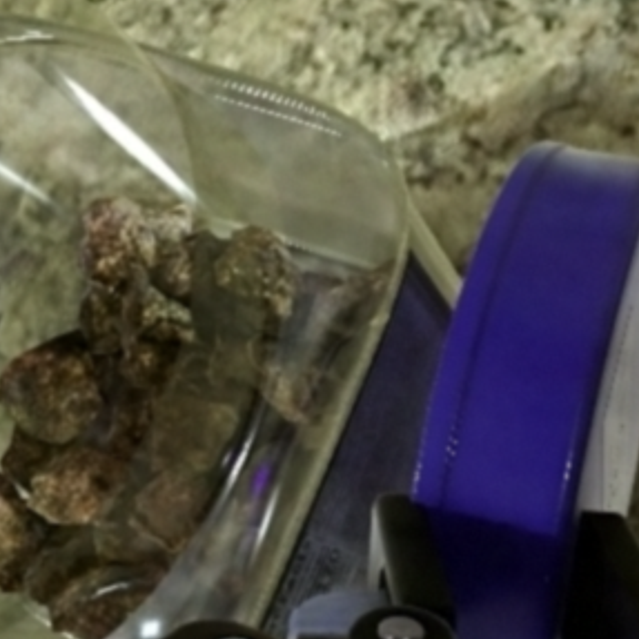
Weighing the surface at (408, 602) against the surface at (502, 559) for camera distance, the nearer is the surface at (408, 602).
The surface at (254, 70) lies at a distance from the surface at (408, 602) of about 0.257 metres.
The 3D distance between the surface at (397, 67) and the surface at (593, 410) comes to 0.209 metres.
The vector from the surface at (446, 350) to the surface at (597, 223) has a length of 0.032 metres.
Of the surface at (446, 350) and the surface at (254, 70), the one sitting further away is the surface at (254, 70).
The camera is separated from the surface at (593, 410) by 0.157 metres.
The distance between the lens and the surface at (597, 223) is 0.171 metres.
